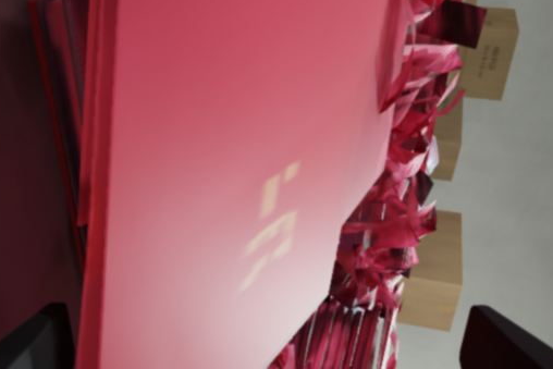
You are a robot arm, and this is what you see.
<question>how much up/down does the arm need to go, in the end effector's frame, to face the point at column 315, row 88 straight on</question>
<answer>Just 23 millimeters up.</answer>
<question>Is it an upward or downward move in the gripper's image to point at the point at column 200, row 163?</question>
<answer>Go up.</answer>
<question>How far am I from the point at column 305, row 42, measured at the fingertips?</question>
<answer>The point at column 305, row 42 is 67 millimeters away.</answer>
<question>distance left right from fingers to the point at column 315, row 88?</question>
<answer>Roughly 14 millimeters to the right for the point at column 315, row 88.</answer>
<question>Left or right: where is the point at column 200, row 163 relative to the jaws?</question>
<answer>Left, as far as I can tell.</answer>
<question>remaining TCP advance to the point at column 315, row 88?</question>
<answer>I'd say 63 millimeters.</answer>
